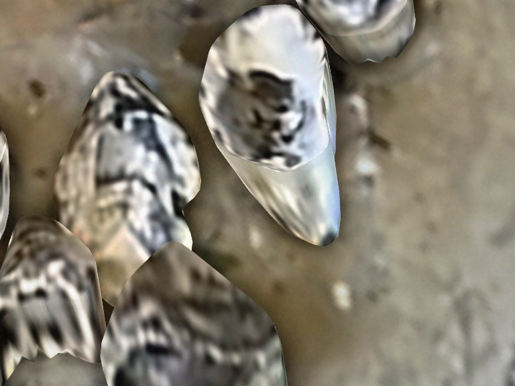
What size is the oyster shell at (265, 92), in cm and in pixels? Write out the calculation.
True size: about 6.8 cm
Opposite edges: (256, 7), (280, 225)
Size in the image = sqrt((280 - 256)^2 + (225 - 7)^2) = 219 px
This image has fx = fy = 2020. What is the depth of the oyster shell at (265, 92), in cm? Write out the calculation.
Distance from the camera = focal length * true size / size in the image = 2020 * 6.8 / 219 = 62.7 cm
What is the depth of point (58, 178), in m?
0.609
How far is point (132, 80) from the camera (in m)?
0.617
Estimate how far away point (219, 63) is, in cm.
60.8
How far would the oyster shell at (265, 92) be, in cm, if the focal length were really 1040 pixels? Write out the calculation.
Distance from the camera = focal length * true size / size in the image = 1040 * 6.8 / 219 = 32.3 cm
